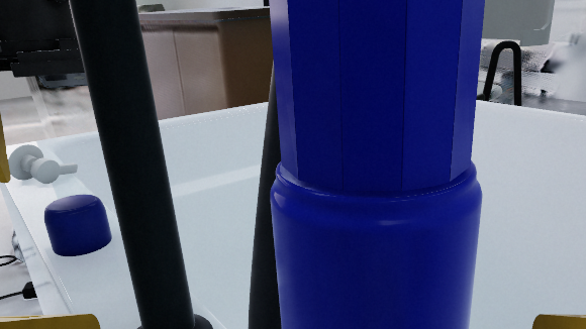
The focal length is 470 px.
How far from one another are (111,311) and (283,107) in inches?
10.24

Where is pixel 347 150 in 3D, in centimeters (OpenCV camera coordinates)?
(0.9, -0.2, 7.9)

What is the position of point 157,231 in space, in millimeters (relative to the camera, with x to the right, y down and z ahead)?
(-66, 34, 236)

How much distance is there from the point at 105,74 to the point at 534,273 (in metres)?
0.741

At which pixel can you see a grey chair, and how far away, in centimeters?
(532, 2), 172.6 centimeters

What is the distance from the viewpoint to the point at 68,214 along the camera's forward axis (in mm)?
368

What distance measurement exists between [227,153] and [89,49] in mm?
643

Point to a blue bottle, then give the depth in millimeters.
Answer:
(404, 287), 82 millimeters

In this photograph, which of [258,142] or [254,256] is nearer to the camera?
[254,256]

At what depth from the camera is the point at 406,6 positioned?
0.232 ft

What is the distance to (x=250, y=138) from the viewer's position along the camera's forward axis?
2.914ft

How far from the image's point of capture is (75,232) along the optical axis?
0.370 m

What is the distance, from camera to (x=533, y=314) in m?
0.737

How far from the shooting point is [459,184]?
0.083m

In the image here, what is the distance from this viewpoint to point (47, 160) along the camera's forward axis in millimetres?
541

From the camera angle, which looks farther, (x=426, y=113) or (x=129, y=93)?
(x=129, y=93)

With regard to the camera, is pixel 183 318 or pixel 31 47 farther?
pixel 31 47

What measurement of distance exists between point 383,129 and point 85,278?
323mm

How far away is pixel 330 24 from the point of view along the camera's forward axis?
7.4cm
